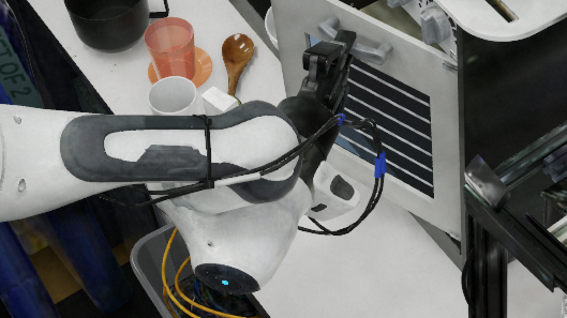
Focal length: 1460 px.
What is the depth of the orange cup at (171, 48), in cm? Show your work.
Physical span ≈ 7.1 cm
Endpoints: (147, 50), (194, 47)
Span in pixels = √((194 − 147)² + (50 − 47)²) = 47 px
Distance = focal length × physical span / span in pixels = 1460 × 7.1 / 47 = 220.6 cm
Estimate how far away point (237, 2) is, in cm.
226.9
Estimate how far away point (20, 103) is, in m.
2.399
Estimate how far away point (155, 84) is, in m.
2.091
